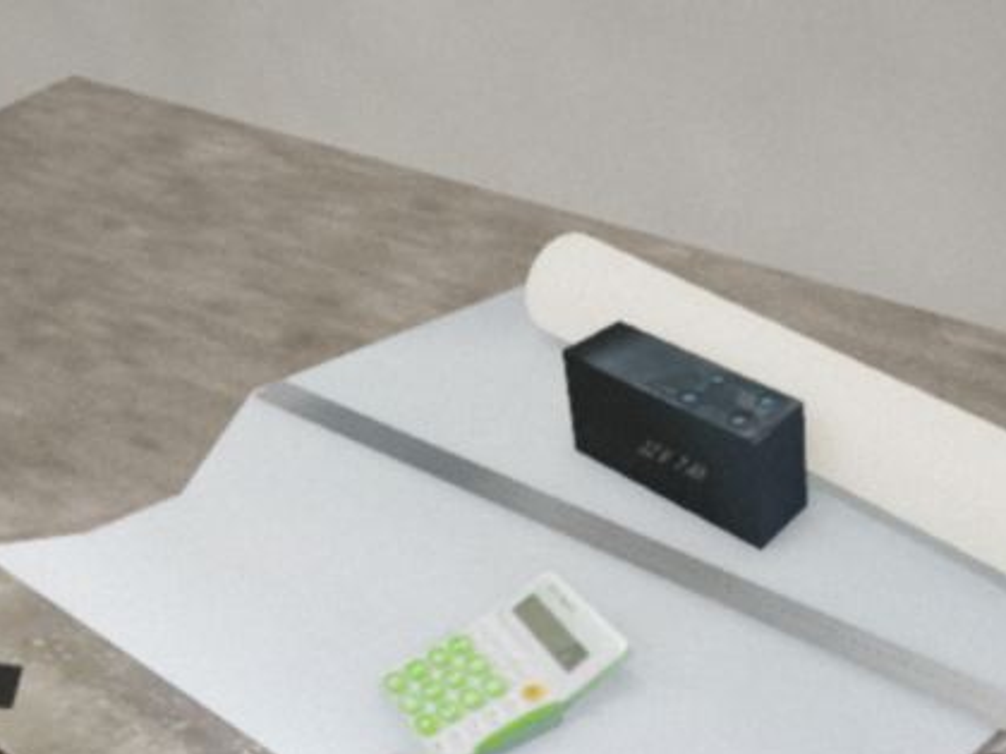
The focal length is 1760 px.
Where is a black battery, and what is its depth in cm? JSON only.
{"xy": [679, 400], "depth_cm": 130.0}
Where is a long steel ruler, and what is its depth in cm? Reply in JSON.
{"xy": [465, 472], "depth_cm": 141.4}
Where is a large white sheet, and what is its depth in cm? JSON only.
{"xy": [264, 606], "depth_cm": 130.7}
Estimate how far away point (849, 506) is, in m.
1.338
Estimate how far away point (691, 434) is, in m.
1.298
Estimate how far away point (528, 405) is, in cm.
149.1
